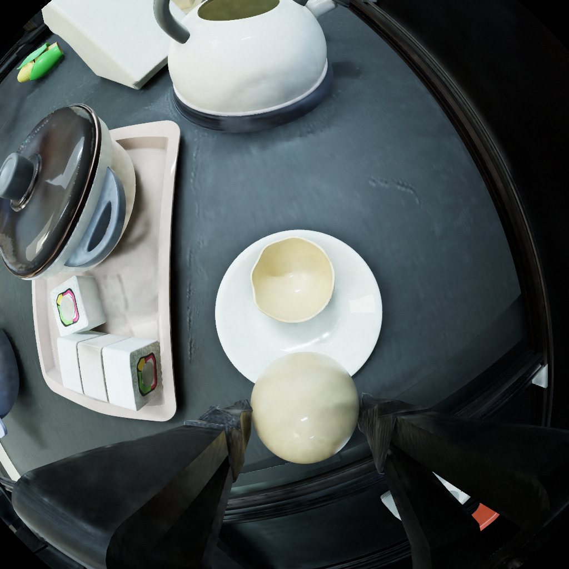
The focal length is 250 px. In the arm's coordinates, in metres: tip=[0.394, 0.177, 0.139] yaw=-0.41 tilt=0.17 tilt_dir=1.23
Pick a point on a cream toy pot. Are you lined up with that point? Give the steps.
Cream toy pot: pixel (91, 250)
Where the gripper would land: (298, 359)
Gap right in the image ≈ -0.111 m
Gap up in the image ≈ 0.065 m
Image right, in the arm's axes = (cos(yaw), sin(yaw)) = (cos(-0.41), sin(-0.41)) = (0.917, -0.399)
Image up, in the arm's axes = (-sin(yaw), cos(yaw)) = (0.399, 0.917)
Move = gap right * image right + gap up * image up = -0.111 * (0.917, -0.399) + 0.065 * (0.399, 0.917) = (-0.076, 0.104) m
New position = tip + move = (0.394, 0.177) + (-0.076, 0.104) = (0.318, 0.281) m
Distance to move = sqrt((-0.076)^2 + 0.104^2) = 0.129 m
Lined up (within 0.02 m)? 0.129 >= 0.02, so no
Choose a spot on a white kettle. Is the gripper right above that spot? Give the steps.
White kettle: pixel (243, 79)
Where the gripper would land: (298, 359)
Gap right in the image ≈ -0.033 m
Gap up in the image ≈ 0.168 m
Image right, in the arm's axes = (cos(yaw), sin(yaw)) = (cos(-0.41), sin(-0.41)) = (0.917, -0.399)
Image up, in the arm's axes = (-sin(yaw), cos(yaw)) = (0.399, 0.917)
Move = gap right * image right + gap up * image up = -0.033 * (0.917, -0.399) + 0.168 * (0.399, 0.917) = (0.037, 0.167) m
New position = tip + move = (0.394, 0.177) + (0.037, 0.167) = (0.431, 0.344) m
Distance to move = sqrt(0.037^2 + 0.167^2) = 0.171 m
Lined up (within 0.02 m)? 0.171 >= 0.02, so no
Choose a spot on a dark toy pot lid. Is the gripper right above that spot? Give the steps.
Dark toy pot lid: pixel (45, 200)
Where the gripper would land: (298, 359)
Gap right in the image ≈ -0.132 m
Gap up in the image ≈ 0.091 m
Image right, in the arm's axes = (cos(yaw), sin(yaw)) = (cos(-0.41), sin(-0.41)) = (0.917, -0.399)
Image up, in the arm's axes = (-sin(yaw), cos(yaw)) = (0.399, 0.917)
Move = gap right * image right + gap up * image up = -0.132 * (0.917, -0.399) + 0.091 * (0.399, 0.917) = (-0.085, 0.136) m
New position = tip + move = (0.394, 0.177) + (-0.085, 0.136) = (0.309, 0.313) m
Distance to move = sqrt((-0.085)^2 + 0.136^2) = 0.160 m
Lined up (within 0.02 m)? 0.160 >= 0.02, so no
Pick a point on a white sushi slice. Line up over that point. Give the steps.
White sushi slice: pixel (71, 362)
Where the gripper would land: (298, 359)
Gap right in the image ≈ -0.146 m
Gap up in the image ≈ -0.003 m
Image right, in the arm's axes = (cos(yaw), sin(yaw)) = (cos(-0.41), sin(-0.41)) = (0.917, -0.399)
Image up, in the arm's axes = (-sin(yaw), cos(yaw)) = (0.399, 0.917)
Move = gap right * image right + gap up * image up = -0.146 * (0.917, -0.399) + (-0.003) * (0.399, 0.917) = (-0.135, 0.056) m
New position = tip + move = (0.394, 0.177) + (-0.135, 0.056) = (0.259, 0.233) m
Distance to move = sqrt((-0.135)^2 + 0.056^2) = 0.146 m
Lined up before moving (within 0.02 m)? 0.146 >= 0.02, so no
